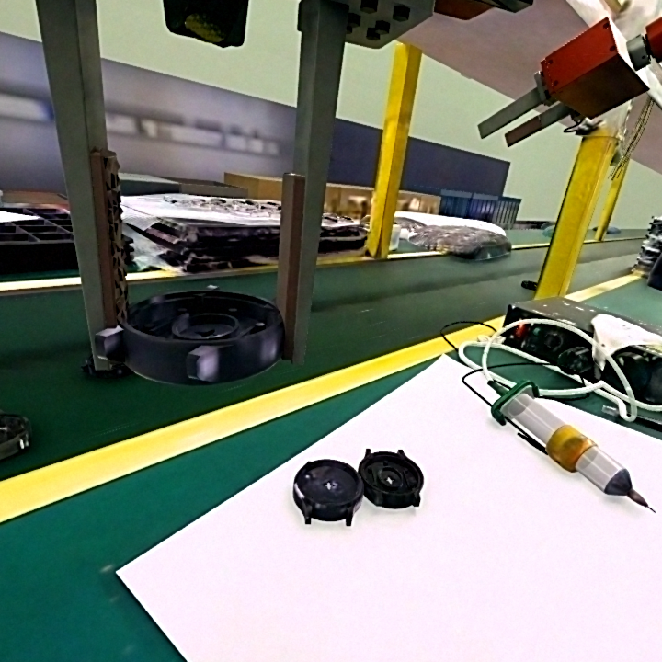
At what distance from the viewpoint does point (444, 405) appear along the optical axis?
16.79 inches

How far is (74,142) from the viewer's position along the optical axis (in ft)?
0.31

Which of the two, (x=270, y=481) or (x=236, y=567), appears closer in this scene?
(x=236, y=567)

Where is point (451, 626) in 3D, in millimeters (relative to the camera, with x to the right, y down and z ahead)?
(64, 153, 214)

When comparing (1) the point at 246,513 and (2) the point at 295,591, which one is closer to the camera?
(2) the point at 295,591

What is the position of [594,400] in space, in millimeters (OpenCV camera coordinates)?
(313, 82, 477)

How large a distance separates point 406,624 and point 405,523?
0.07 metres

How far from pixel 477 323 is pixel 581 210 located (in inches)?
11.77

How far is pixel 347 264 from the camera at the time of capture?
1.05m

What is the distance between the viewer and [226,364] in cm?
11.0

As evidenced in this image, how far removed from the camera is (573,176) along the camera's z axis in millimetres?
742

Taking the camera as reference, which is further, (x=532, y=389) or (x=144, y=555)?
(x=532, y=389)

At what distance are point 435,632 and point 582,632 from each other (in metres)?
0.08

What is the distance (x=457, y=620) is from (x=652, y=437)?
0.33 meters

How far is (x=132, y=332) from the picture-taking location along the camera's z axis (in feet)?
0.36

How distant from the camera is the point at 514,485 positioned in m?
0.32

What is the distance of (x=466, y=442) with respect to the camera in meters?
0.37

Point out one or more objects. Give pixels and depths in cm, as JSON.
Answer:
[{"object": "watch case", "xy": [176, 356], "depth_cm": 10.7}, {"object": "syringe", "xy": [561, 438], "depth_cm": 34.5}, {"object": "white hose", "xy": [621, 404], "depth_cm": 43.6}, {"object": "white wipe", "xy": [605, 335], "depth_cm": 50.9}]
